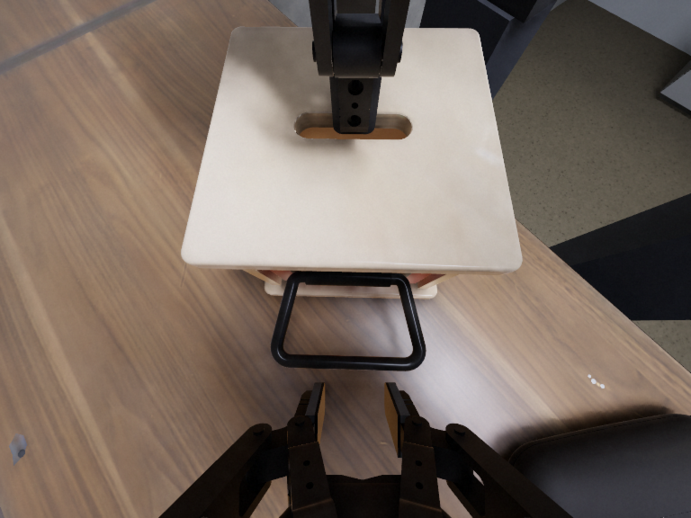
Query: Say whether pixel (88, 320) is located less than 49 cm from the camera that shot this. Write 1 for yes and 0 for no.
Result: 1
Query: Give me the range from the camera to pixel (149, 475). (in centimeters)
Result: About 17 cm.
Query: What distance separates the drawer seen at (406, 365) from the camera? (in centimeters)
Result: Looks like 15 cm.
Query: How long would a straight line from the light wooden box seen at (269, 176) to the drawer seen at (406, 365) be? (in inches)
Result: About 5 in.
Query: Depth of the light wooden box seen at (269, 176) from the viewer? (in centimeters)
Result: It's 11 cm away.
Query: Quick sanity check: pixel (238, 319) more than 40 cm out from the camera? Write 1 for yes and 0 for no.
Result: 0
